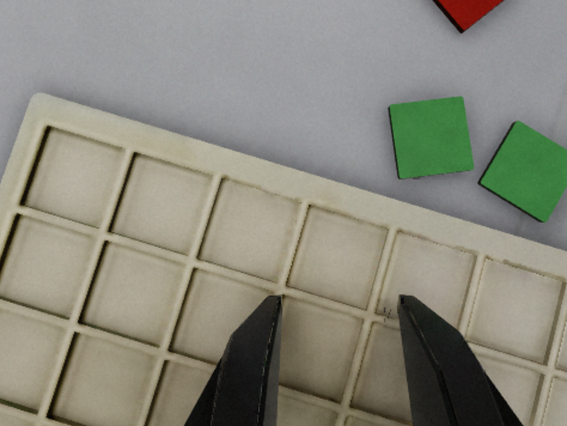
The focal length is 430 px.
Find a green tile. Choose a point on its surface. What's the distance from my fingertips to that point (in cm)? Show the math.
Where the fingertips would meet: at (340, 301), depth ≈ 10.8 cm
Green tile: at (440, 140), depth ≈ 14.1 cm
Forward = object depth − fingertip depth = 14.1 − 10.8 = 3.3 cm
Right of the fingertips ≈ 3.5 cm
Down from the fingertips ≈ -4.3 cm
Distance = √(forward² + right² + down²) = √(3.3² + 3.5² + (-4.3)²) = 6.5 cm
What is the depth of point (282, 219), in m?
0.139
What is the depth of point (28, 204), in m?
0.138
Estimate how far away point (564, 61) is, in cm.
14.8
